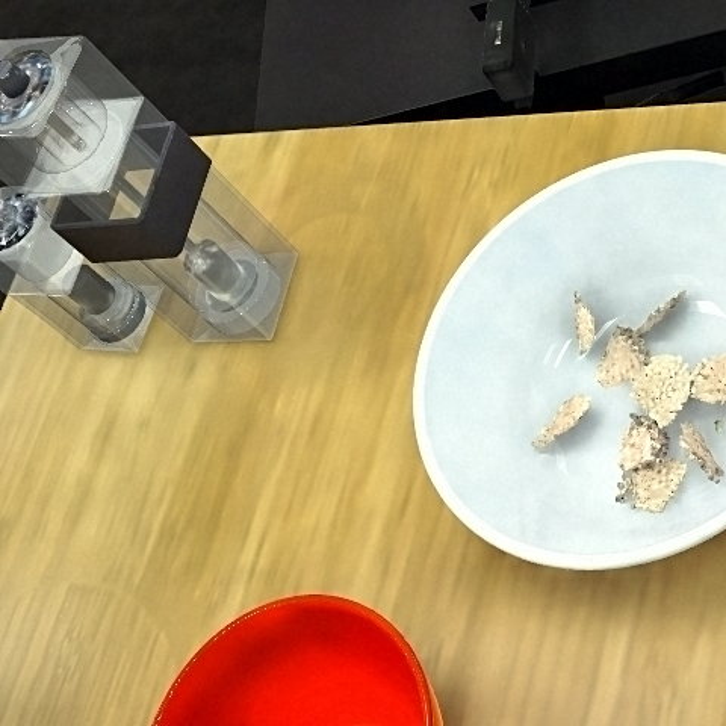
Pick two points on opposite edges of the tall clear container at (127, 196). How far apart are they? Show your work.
True size ≈ 6.2 cm
Endpoints: (77, 249), (187, 135)
Size in the image = √((187 - 77)² + (249 - 135)²) = 158 px
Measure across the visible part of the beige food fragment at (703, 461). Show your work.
True size ≈ 2.4 cm
Endpoints: (680, 425), (717, 483)
Size in the image = √((717 - 680)² + (483 - 425)²) = 69 px
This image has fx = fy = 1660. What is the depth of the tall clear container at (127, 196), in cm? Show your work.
Distance = focal length · true size / size in the image = 1660 · 6.2 / 158 = 65.1 cm
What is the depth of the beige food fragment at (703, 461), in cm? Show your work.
Distance = focal length · true size / size in the image = 1660 · 2.4 / 69 = 57.7 cm
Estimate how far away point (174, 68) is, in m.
2.12
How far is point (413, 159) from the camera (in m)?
0.71
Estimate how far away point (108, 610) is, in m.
0.66
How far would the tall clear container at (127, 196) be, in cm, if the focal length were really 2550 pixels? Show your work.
Distance = focal length · true size / size in the image = 2550 · 6.2 / 158 = 100.1 cm
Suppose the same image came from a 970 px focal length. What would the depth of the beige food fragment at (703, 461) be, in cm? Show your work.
Distance = focal length · true size / size in the image = 970 · 2.4 / 69 = 33.7 cm
